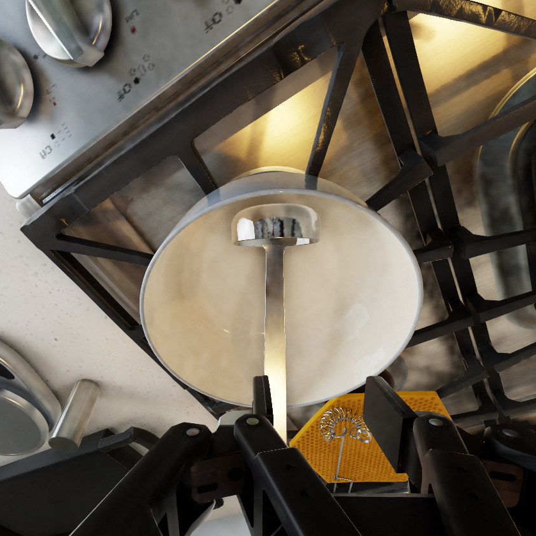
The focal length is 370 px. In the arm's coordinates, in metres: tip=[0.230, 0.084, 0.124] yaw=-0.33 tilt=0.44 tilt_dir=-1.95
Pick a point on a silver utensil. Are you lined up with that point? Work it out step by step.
Silver utensil: at (271, 235)
Going straight down, the gripper lands at: (288, 243)
Offset right in the image ≈ -0.016 m
Offset up in the image ≈ 0.035 m
Image right, in the arm's axes = (cos(yaw), sin(yaw)) = (cos(-0.33), sin(-0.33)) = (0.946, -0.324)
Image up, in the arm's axes = (-sin(yaw), cos(yaw)) = (0.324, 0.946)
Move = offset right · image right + offset up · image up = -0.016 · (0.946, -0.324) + 0.035 · (0.324, 0.946) = (-0.004, 0.038) m
Goal = tip + move = (0.230, 0.084) + (-0.004, 0.038) = (0.226, 0.122) m
Distance to move = √((-0.004)² + 0.038²) = 0.038 m
Lined up (within 0.02 m)? 0.038 ≥ 0.02, so no
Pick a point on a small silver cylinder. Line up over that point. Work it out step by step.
Small silver cylinder: at (73, 428)
Going straight down, the gripper lands at: (288, 243)
Offset right in the image ≈ -0.220 m
Offset up in the image ≈ -0.210 m
Image right, in the arm's axes = (cos(yaw), sin(yaw)) = (cos(-0.33), sin(-0.33)) = (0.946, -0.324)
Image up, in the arm's axes = (-sin(yaw), cos(yaw)) = (0.324, 0.946)
Move = offset right · image right + offset up · image up = -0.220 · (0.946, -0.324) + (-0.210) · (0.324, 0.946) = (-0.276, -0.127) m
Goal = tip + move = (0.230, 0.084) + (-0.276, -0.127) = (-0.046, -0.043) m
Distance to move = √((-0.276)² + (-0.127)²) = 0.304 m
Lined up before the move (within 0.02 m)? 0.304 ≥ 0.02, so no
